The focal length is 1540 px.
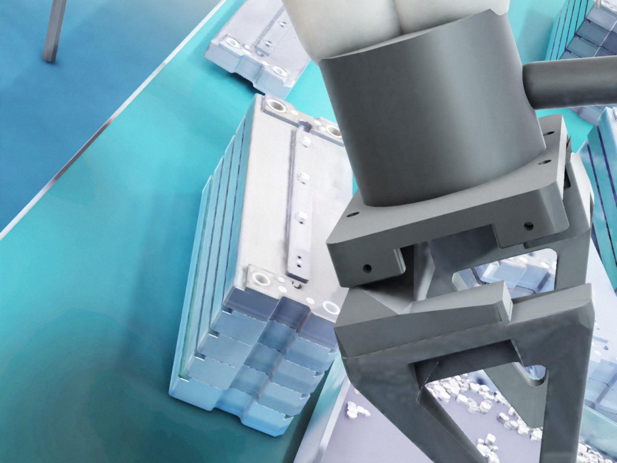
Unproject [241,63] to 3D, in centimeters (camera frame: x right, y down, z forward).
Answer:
(-3.8, -9.6, 88.2)

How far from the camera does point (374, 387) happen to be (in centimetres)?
40.8

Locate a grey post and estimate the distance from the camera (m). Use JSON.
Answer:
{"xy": [51, 29], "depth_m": 2.341}

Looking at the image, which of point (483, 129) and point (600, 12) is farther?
point (600, 12)

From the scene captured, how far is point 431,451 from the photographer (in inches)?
16.54

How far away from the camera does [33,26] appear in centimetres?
243.8

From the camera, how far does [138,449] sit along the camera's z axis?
0.61 m

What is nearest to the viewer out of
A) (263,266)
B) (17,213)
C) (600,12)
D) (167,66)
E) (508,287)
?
(263,266)

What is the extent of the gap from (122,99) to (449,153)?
1.99 metres

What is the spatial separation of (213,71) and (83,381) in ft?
1.02

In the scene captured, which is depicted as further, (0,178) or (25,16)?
(25,16)

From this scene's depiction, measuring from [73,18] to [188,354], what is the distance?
1.95 meters

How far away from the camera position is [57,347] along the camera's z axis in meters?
0.63

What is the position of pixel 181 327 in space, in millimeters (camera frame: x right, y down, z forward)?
(-56, 42, 676)

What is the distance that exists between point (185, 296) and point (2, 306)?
94 mm

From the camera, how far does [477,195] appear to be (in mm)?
418

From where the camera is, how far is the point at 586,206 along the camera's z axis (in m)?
0.47

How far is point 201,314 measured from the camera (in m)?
0.66
